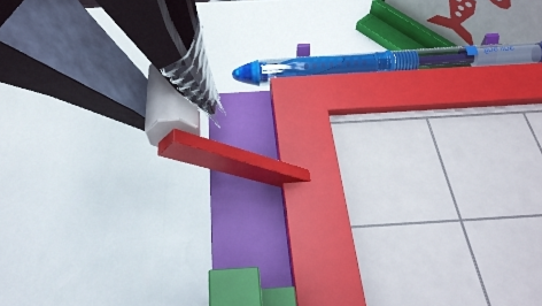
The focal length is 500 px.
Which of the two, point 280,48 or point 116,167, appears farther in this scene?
point 280,48

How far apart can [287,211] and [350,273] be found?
0.092ft

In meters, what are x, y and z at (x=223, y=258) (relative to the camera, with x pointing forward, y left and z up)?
(0.162, 0.016, -0.034)

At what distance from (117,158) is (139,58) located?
0.093m

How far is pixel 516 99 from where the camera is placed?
0.194m

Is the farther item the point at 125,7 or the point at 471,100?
the point at 471,100

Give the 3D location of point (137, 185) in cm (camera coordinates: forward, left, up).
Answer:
(31.5, 8.5, -2.1)

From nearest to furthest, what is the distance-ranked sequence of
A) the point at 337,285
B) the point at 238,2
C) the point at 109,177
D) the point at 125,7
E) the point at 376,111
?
the point at 125,7, the point at 337,285, the point at 376,111, the point at 109,177, the point at 238,2

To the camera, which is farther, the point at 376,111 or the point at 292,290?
the point at 376,111

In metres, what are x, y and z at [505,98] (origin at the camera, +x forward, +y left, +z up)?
(0.194, -0.088, 0.020)

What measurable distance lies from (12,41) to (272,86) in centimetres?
9.6

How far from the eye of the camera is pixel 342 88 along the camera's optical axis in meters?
0.195

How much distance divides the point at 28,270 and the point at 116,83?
0.592ft

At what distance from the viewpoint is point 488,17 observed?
33.9 centimetres

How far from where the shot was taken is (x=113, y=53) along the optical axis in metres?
0.158

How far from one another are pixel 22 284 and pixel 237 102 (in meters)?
0.174

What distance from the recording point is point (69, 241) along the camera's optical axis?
0.292 m

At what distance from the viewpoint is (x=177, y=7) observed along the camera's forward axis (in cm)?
14.9

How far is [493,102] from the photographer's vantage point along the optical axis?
195 mm

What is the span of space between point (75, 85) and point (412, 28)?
0.976 ft

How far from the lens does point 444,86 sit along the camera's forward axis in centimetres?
19.7

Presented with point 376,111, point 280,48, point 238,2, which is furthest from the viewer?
point 238,2

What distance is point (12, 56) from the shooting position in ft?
0.419
